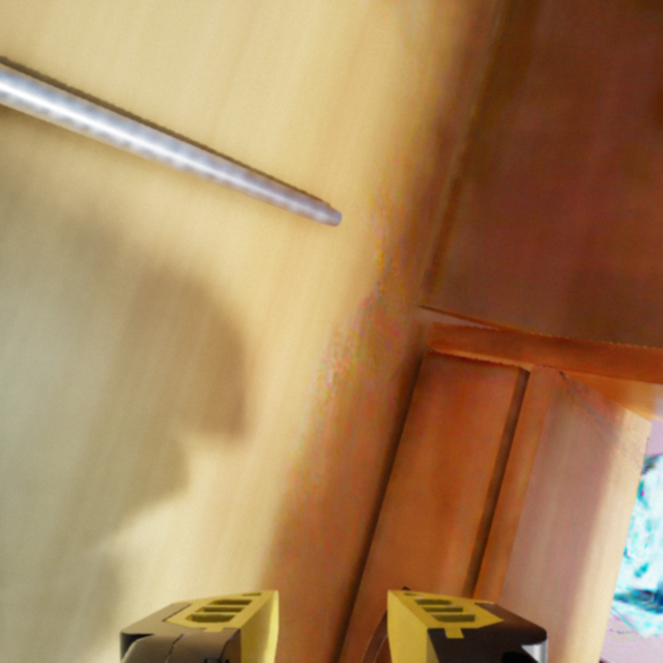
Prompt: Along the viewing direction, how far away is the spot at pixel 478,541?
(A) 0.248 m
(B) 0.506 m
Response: A

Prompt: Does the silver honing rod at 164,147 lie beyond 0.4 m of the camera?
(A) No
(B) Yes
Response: A

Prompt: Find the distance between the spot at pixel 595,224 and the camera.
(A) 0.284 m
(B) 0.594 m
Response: A

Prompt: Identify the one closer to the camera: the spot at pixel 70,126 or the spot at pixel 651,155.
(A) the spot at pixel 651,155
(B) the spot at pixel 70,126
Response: B

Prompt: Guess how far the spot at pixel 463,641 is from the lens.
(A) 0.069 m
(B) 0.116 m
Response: B

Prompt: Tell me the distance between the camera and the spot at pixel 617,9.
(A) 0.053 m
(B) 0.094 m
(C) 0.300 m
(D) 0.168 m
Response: C

